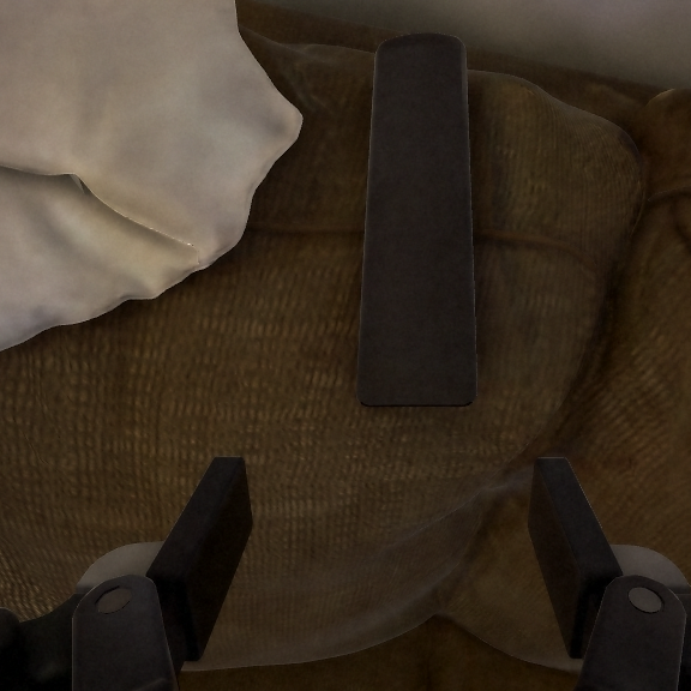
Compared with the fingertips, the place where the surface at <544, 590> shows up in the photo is lower.
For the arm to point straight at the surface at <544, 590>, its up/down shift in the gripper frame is 21.2 cm down.
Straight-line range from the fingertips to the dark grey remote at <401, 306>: 8.2 cm.
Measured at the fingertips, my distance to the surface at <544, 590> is 28.5 cm.
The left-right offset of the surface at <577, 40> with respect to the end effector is 12.3 cm right.
